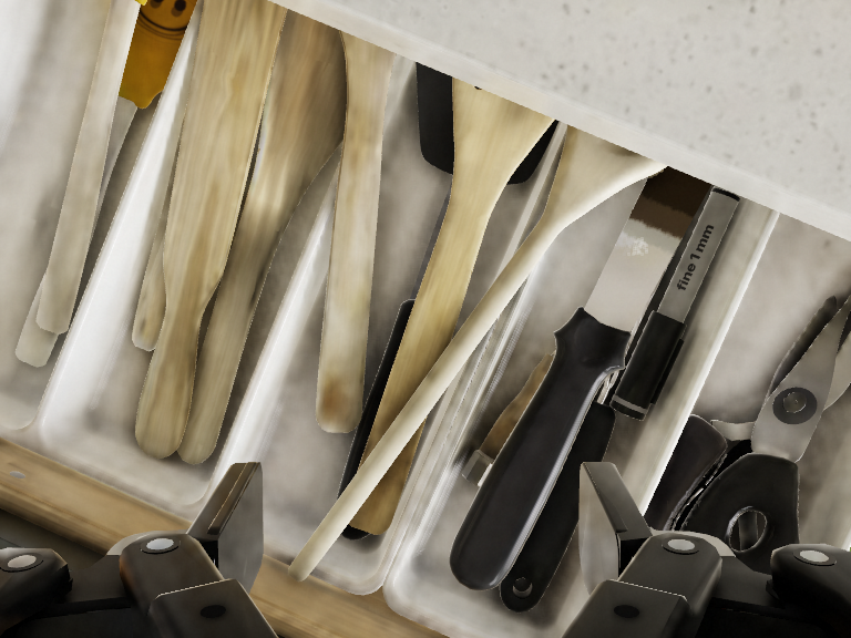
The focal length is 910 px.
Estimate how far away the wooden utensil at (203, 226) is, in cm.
45.5
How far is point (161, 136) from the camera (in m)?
0.433
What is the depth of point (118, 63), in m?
0.435
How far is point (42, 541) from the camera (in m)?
0.388
